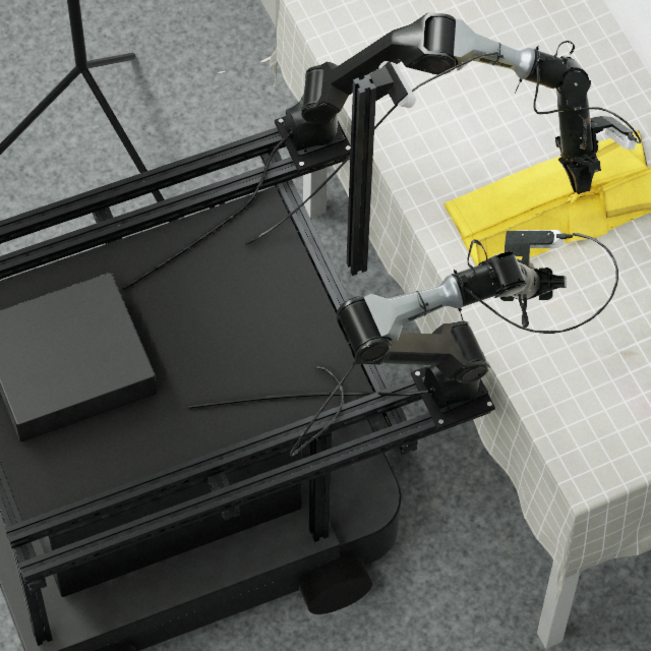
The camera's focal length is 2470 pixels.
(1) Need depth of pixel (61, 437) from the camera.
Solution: ~4.39 m
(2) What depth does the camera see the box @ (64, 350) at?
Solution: ~4.40 m
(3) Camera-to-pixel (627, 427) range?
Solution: ~4.39 m
